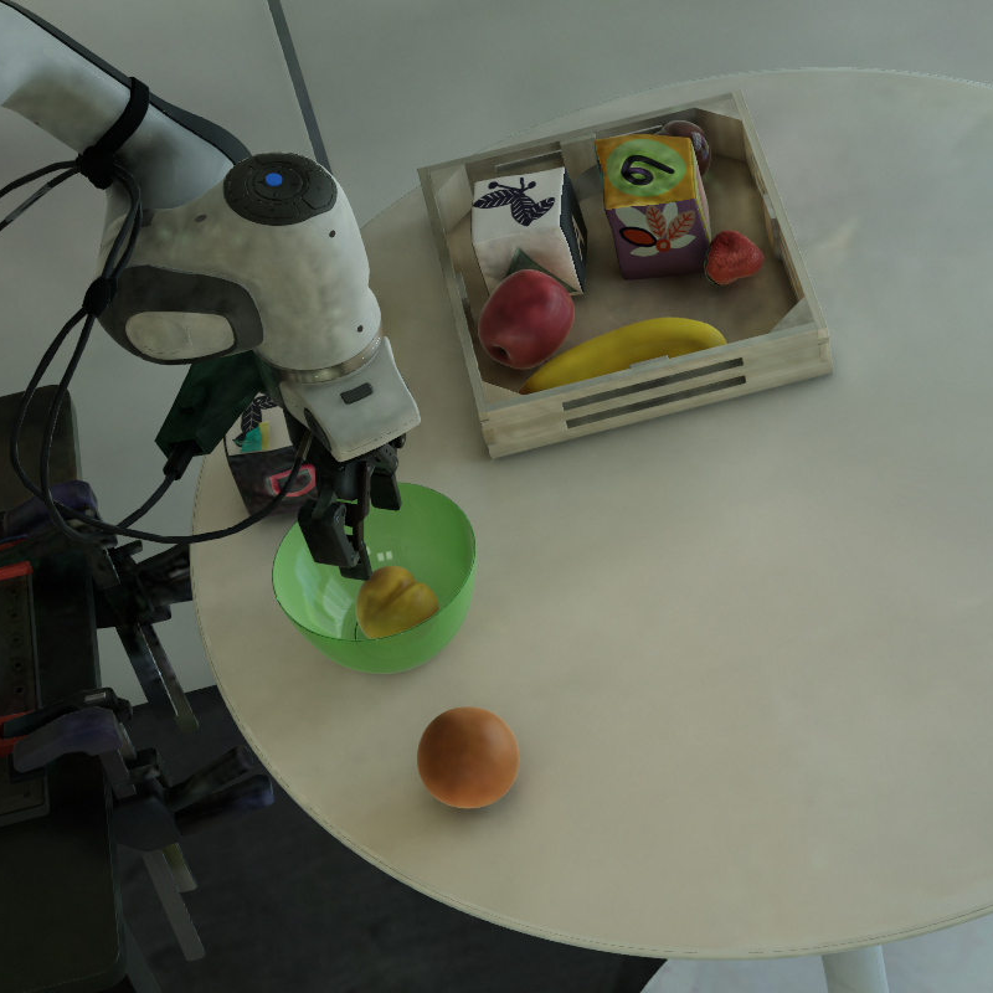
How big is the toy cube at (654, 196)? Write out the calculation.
Real size ≈ 11.9 cm
Edges: (643, 134), (668, 276)
Apparent size = √((668 − 643)² + (276 − 134)²) = 144 px
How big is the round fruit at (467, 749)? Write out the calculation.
Real size ≈ 7.2 cm
Edges: (467, 706), (467, 808)
Apparent size = 808 − 706 = 102 px
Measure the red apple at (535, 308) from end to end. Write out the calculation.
Real size ≈ 8.1 cm
Edges: (490, 354), (560, 284)
Apparent size = √((560 − 490)² + (354 − 284)²) = 99 px
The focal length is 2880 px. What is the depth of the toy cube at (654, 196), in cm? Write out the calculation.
Distance from the camera = focal length × real size / apparent size = 2880 × 11.9 / 144 = 238.0 cm
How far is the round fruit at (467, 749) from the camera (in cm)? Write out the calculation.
Distance from the camera = focal length × real size / apparent size = 2880 × 7.2 / 102 = 203.3 cm
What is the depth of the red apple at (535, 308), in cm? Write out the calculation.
Distance from the camera = focal length × real size / apparent size = 2880 × 8.1 / 99 = 235.6 cm
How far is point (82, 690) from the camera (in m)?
2.196
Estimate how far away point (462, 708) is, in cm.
204.4
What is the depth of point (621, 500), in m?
2.240
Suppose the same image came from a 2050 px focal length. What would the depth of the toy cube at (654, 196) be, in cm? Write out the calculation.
Distance from the camera = focal length × real size / apparent size = 2050 × 11.9 / 144 = 169.4 cm
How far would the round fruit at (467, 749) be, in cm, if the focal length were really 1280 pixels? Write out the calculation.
Distance from the camera = focal length × real size / apparent size = 1280 × 7.2 / 102 = 90.4 cm
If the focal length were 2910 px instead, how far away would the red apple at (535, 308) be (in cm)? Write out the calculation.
Distance from the camera = focal length × real size / apparent size = 2910 × 8.1 / 99 = 238.1 cm
